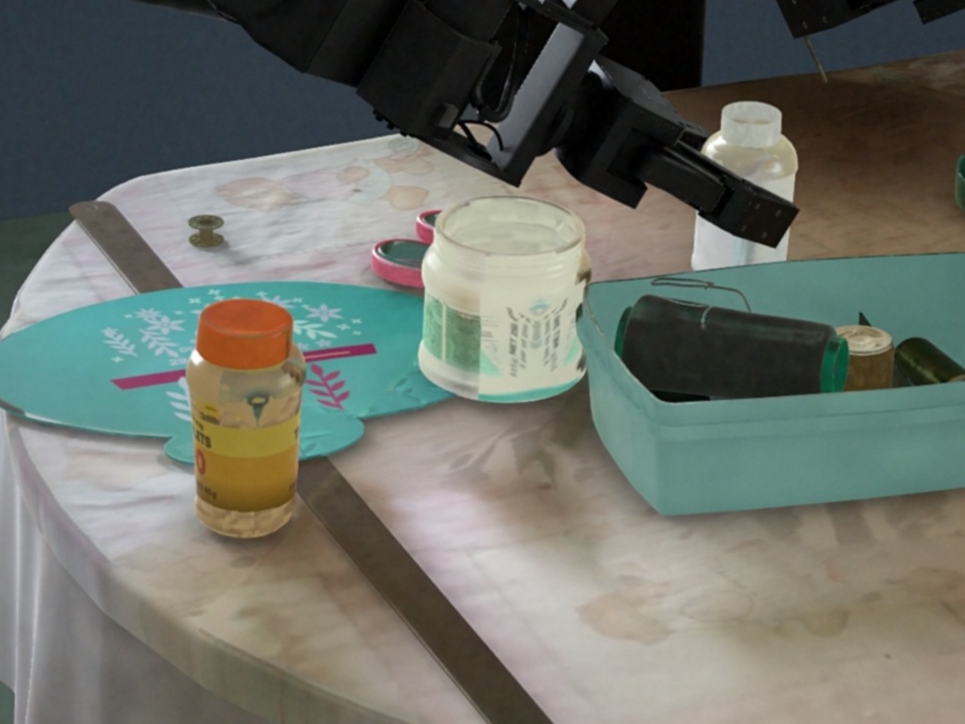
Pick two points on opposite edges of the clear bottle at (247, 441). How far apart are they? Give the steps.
True size ≈ 5.2 cm
Edges: (193, 445), (299, 438)
Size in pixels = √((299 - 193)² + (445 - 438)²) = 106 px
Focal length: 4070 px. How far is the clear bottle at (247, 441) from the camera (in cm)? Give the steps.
Depth = focal length × true size / size in pixels = 4070 × 5.2 / 106 = 199.7 cm
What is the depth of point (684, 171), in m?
2.203
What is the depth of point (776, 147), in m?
2.249
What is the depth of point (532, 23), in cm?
261.9
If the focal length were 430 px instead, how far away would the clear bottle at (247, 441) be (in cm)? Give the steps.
Depth = focal length × true size / size in pixels = 430 × 5.2 / 106 = 21.1 cm
